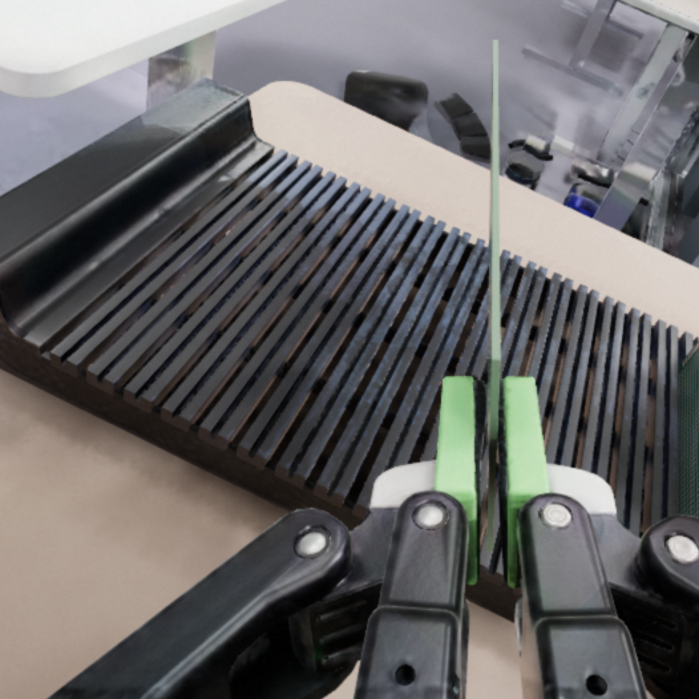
(1) What is the distance between the black slotted rack @ x=61, y=273 and pixel x=339, y=529, measured point to point (cm)?
Solution: roughly 21.1 centimeters
(2) Estimate the real-world distance between pixel x=19, y=300 and pixel x=206, y=561. Answer in cm.
Solution: roughly 11.8 centimeters
(3) Quick one: depth of the black slotted rack @ x=61, y=273 (cm)?
Solution: roughly 28.3 centimeters
(4) Give me the depth of pixel x=525, y=585. Answer in cm.
Solution: roughly 10.5 centimeters
(5) delta depth pixel x=651, y=278 vs pixel x=206, y=561 (cm)?
Solution: roughly 16.7 centimeters
